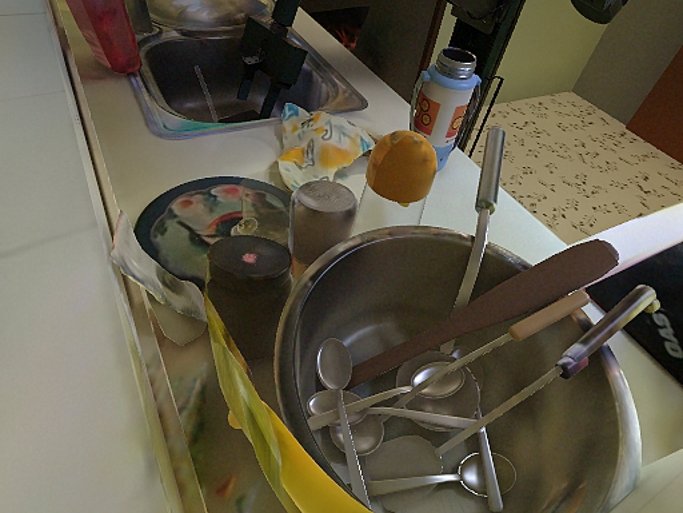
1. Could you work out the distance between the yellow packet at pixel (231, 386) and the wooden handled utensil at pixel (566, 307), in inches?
About 10.9 inches.
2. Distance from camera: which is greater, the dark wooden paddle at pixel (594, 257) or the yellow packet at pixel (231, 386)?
The dark wooden paddle.
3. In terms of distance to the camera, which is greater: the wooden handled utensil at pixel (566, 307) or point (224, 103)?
Point (224, 103).
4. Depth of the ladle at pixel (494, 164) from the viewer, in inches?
About 17.7 inches.
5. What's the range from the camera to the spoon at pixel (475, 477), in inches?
About 14.3 inches.
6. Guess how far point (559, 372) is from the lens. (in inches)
About 12.7 inches.
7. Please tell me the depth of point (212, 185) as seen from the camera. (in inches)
About 22.6 inches.
